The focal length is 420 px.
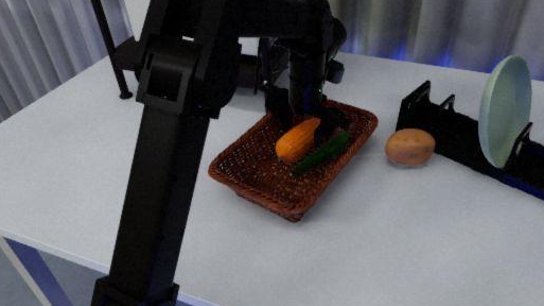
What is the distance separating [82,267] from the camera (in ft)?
5.158

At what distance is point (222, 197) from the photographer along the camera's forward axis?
2.382 feet

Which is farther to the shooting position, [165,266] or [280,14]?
[280,14]

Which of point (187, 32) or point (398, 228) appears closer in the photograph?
point (187, 32)

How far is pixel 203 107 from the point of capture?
1.377 ft

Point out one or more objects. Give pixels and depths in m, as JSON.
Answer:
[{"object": "corn cob", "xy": [291, 147], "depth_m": 0.732}, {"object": "light green plate", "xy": [499, 129], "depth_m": 0.725}, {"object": "brown potato", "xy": [416, 150], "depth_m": 0.715}, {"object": "green vegetable", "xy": [318, 156], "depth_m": 0.737}, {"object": "black shelf rack", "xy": [120, 53], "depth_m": 0.920}]

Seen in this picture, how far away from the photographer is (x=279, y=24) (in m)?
0.500

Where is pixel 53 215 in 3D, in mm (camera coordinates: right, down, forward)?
(-361, 103, 718)

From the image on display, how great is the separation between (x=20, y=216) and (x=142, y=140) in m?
0.439

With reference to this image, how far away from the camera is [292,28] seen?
0.529 metres

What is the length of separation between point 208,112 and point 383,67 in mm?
732

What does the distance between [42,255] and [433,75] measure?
1507mm

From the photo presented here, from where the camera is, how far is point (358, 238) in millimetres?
637

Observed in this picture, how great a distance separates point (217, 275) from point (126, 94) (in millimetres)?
561

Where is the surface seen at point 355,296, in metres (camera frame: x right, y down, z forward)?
(0.113, 0.194, 0.562)

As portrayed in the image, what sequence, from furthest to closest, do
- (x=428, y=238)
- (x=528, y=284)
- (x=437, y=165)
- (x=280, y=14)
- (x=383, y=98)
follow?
(x=383, y=98)
(x=437, y=165)
(x=428, y=238)
(x=528, y=284)
(x=280, y=14)

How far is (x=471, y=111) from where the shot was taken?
88.1cm

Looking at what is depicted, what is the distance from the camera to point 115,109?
0.962m
